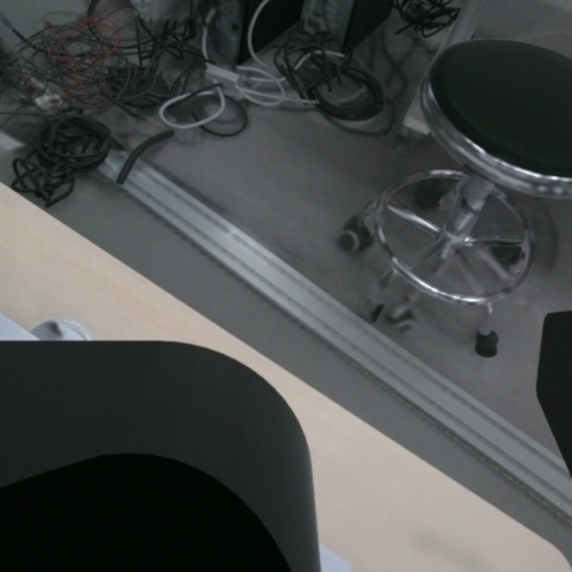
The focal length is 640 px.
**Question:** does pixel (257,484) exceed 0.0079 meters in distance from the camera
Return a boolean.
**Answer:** True

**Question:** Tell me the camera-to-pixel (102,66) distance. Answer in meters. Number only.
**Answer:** 1.41

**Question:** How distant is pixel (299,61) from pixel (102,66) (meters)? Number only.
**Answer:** 0.47

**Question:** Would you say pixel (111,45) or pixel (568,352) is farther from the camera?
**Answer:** pixel (111,45)

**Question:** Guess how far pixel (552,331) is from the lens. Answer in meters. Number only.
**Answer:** 0.10

